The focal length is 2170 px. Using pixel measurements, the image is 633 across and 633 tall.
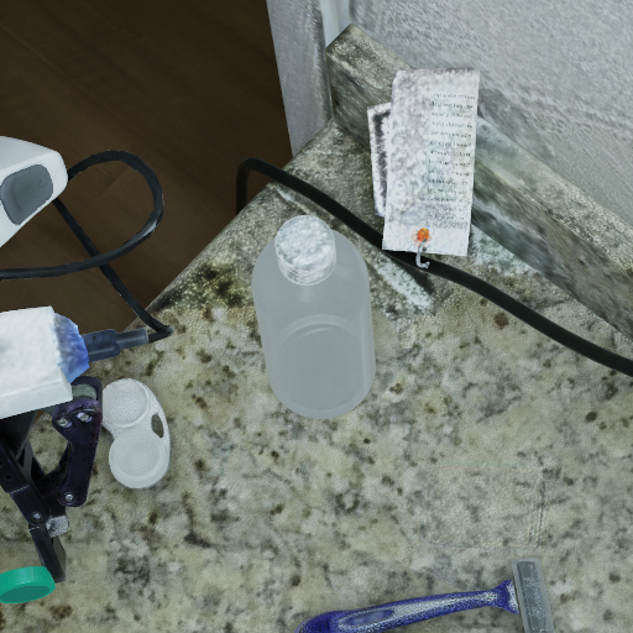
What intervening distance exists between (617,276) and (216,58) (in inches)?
46.92

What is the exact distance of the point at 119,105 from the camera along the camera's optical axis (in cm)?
222.9

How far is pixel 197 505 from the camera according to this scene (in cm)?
113.7

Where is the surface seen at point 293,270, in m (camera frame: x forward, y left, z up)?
(1.018, 0.011, 0.022)

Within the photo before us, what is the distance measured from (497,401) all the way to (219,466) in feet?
0.50

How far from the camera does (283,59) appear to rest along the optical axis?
1237 millimetres

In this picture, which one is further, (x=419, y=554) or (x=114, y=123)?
(x=114, y=123)

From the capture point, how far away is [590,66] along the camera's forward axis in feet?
3.29

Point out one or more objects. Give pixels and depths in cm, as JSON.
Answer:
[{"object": "clear bottle", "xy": [335, 371], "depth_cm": 109.3}, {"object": "power cord", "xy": [569, 341], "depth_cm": 99.8}, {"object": "dark blue razor", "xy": [325, 622], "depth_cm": 109.4}]

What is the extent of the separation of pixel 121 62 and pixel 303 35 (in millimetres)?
1086

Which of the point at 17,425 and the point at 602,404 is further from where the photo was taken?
the point at 602,404

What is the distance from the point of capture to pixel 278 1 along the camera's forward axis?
1177 millimetres

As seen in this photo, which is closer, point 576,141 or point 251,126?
point 576,141

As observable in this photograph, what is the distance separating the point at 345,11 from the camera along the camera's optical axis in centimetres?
115.8

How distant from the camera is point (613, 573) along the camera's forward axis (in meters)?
1.10

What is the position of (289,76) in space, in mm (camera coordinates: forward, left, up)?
(1249, 15, 139)

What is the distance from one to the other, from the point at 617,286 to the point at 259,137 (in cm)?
111.8

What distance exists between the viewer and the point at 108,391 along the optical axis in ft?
3.79
